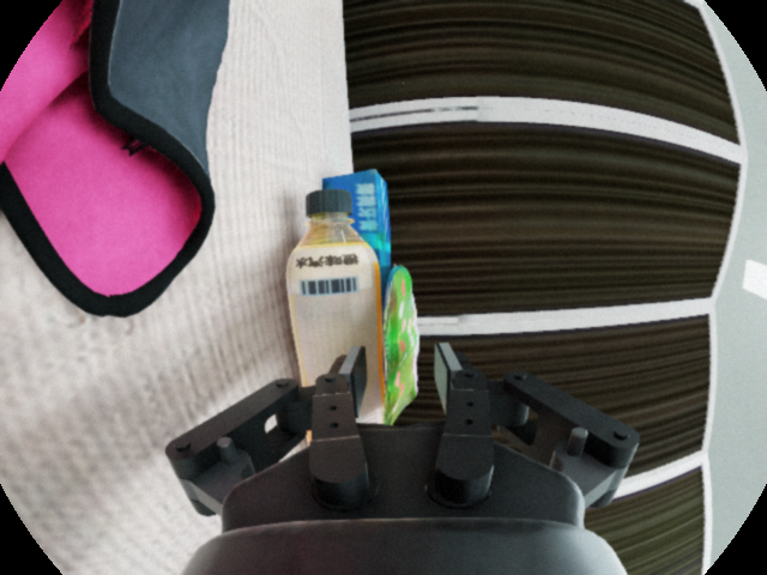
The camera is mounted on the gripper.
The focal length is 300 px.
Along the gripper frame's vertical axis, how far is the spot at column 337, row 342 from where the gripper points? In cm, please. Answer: 0.5 centimetres up.
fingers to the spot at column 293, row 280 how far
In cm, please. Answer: About 8.1 centimetres.
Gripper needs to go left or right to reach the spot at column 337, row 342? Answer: Left.
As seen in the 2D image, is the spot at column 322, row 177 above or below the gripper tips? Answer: Above.
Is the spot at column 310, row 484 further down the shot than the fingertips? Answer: Yep.
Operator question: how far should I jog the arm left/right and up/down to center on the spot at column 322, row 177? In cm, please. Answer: 7.0 centimetres left and 12.2 centimetres up.
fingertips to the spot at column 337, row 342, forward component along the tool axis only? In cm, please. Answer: About 2.1 centimetres.
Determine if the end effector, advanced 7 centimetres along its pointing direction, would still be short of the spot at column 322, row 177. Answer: Yep.
